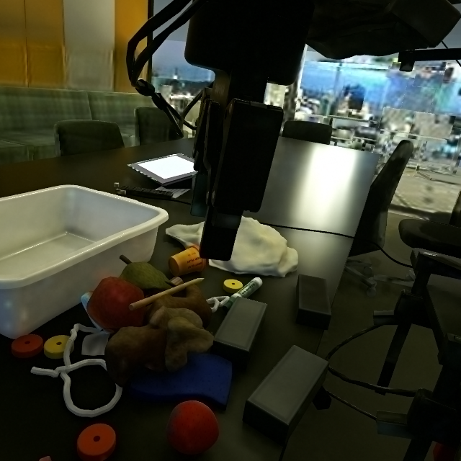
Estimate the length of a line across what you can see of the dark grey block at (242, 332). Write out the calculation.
True size ~ 5.7 cm
Edge pixels: (221, 324), (257, 338)
Apparent size = sqrt((257 - 221)**2 + (338 - 324)**2) = 39 px
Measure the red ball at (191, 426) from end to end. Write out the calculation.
True size ~ 5.0 cm
Edge pixels: (168, 419), (218, 436)
Apparent size = sqrt((218 - 168)**2 + (436 - 419)**2) = 53 px
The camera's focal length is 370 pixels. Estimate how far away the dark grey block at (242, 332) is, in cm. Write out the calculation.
Distance from the camera = focal length * true size / apparent size = 370 * 5.7 / 39 = 54.1 cm
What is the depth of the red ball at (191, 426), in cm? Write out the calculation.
Distance from the camera = focal length * true size / apparent size = 370 * 5.0 / 53 = 34.9 cm
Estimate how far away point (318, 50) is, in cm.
31.1
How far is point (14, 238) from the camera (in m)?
0.69
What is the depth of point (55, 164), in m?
1.41
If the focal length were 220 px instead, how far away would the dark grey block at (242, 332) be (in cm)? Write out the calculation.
Distance from the camera = focal length * true size / apparent size = 220 * 5.7 / 39 = 32.2 cm
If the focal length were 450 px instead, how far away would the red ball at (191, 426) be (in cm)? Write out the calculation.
Distance from the camera = focal length * true size / apparent size = 450 * 5.0 / 53 = 42.5 cm
